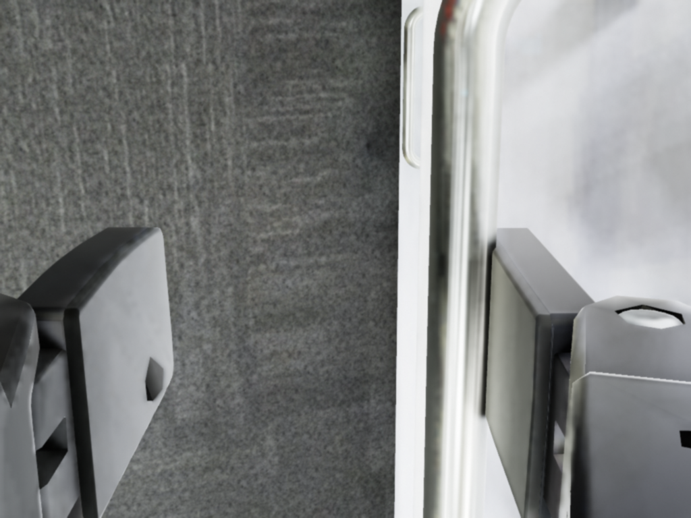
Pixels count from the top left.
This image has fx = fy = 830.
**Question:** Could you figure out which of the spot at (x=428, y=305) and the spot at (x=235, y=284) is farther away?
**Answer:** The spot at (x=235, y=284).

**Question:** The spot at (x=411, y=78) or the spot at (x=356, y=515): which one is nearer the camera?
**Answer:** The spot at (x=411, y=78).

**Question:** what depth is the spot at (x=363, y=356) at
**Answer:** 816 millimetres.

